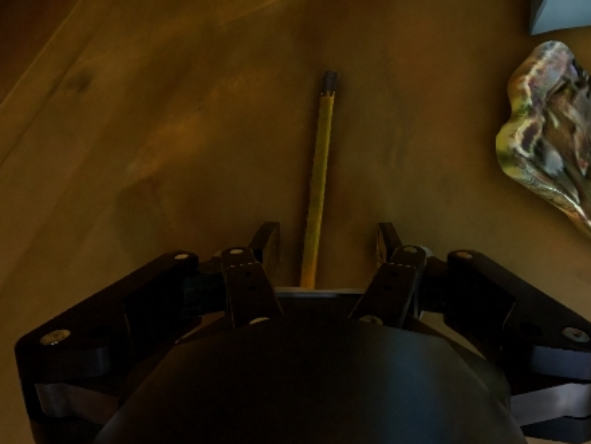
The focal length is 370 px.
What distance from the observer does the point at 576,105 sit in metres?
0.17

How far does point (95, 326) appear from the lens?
0.332 ft

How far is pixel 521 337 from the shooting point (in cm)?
8.5

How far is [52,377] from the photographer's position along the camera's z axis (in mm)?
95

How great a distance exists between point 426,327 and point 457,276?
0.126 feet

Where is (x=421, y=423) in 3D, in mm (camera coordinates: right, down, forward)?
(14, 21, 41)

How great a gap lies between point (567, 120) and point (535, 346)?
0.487 ft

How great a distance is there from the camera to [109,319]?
0.10 metres

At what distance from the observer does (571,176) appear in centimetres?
16.3

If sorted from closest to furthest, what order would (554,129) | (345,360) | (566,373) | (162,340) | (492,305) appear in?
(345,360), (566,373), (492,305), (162,340), (554,129)

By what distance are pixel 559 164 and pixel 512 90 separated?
4.5 cm

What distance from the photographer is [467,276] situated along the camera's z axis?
0.12 metres

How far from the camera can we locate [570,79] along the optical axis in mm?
175

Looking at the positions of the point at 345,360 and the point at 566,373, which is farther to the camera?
the point at 566,373

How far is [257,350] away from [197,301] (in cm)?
9.8

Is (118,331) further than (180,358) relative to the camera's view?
Yes

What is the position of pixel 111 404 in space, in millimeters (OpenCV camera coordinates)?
(-39, 39, 92)
